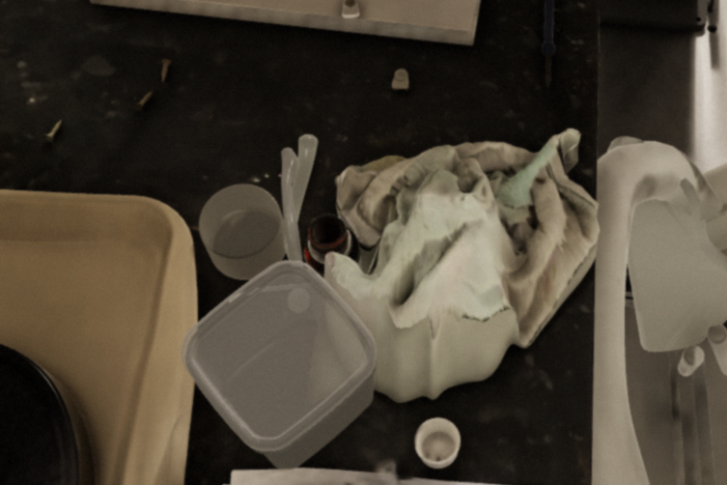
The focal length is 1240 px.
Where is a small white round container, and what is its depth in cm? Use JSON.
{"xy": [434, 451], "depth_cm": 68.0}
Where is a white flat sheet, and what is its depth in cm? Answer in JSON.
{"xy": [359, 479], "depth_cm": 66.9}
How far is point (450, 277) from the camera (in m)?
0.658
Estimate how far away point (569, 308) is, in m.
0.726
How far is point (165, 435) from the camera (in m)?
0.662
